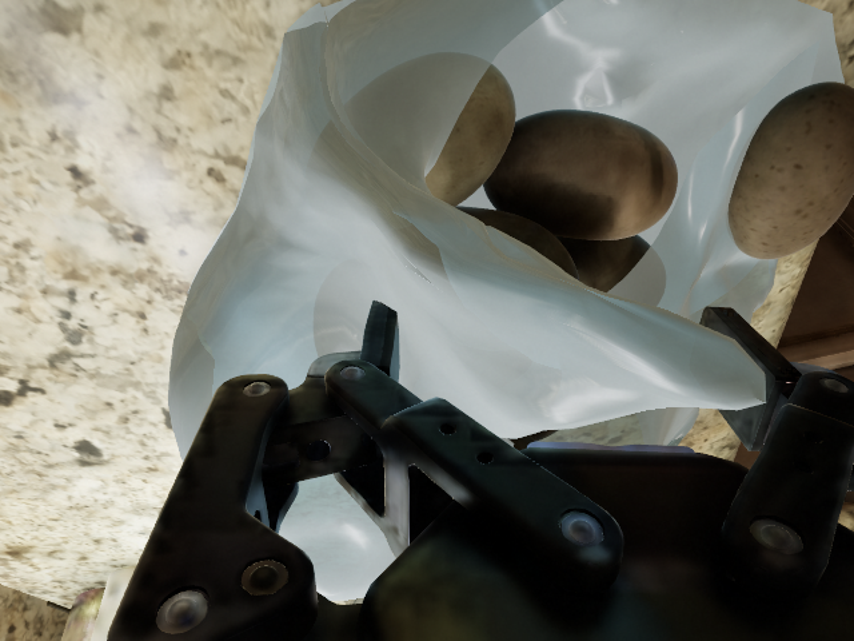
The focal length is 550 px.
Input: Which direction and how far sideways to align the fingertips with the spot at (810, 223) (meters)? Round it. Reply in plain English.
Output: Relative to the jaws, the side-to-side position of the spot at (810, 223) is 0.11 m to the right.
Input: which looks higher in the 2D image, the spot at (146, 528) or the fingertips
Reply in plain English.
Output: In the 2D image, the fingertips appear higher than the spot at (146, 528).
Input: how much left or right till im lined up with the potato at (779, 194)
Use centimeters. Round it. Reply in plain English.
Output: For the fingers to line up with the potato at (779, 194), the hand should shift 9 cm to the right.
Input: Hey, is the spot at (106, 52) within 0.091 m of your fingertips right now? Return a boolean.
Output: false
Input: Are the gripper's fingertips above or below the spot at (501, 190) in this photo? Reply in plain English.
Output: In the photo, the gripper's fingertips are below the spot at (501, 190).
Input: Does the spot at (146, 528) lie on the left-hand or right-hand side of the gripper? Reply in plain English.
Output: Measured against the claw, the spot at (146, 528) lies left.
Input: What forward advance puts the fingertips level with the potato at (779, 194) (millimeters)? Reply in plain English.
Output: Moving straight along its axis, the tool tip reaches the level of the potato at (779, 194) after 51 mm.
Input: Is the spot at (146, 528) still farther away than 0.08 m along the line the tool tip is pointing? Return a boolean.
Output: true
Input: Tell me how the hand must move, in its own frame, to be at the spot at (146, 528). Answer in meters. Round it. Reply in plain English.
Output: The hand-frame displacement from the fingertips to the spot at (146, 528) is 0.26 m to the left, 0.26 m down and 0.15 m forward.
